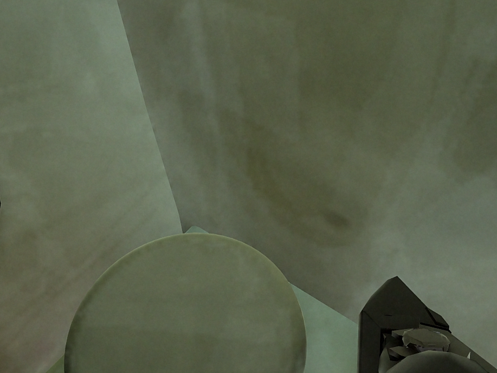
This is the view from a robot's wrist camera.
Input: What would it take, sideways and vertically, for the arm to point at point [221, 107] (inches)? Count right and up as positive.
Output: (0.2, 2.0)
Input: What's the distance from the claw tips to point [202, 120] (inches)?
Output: 2.4
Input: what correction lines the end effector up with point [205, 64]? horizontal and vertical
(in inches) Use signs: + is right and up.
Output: (0.1, 2.4)
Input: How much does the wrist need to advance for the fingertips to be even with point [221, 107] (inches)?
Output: 1.1
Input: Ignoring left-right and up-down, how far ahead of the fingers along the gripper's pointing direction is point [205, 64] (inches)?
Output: 0.9
